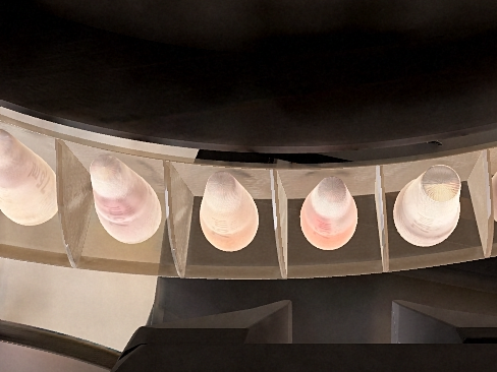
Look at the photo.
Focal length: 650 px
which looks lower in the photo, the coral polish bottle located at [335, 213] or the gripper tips the gripper tips
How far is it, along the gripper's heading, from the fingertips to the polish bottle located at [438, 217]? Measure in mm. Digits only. 31
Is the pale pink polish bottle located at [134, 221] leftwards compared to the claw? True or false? true
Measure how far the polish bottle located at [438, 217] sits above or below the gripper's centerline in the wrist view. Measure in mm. up: 21
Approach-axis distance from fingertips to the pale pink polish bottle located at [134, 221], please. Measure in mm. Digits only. 51
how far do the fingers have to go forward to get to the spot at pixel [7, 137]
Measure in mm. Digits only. 14
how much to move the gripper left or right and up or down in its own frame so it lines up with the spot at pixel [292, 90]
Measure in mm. left: 16; up: 58
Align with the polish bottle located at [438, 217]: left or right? right
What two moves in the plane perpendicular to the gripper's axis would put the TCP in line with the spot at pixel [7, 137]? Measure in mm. left: 95; up: 50
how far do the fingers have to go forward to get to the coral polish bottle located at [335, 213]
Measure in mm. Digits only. 25
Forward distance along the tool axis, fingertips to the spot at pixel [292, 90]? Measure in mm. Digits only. 60
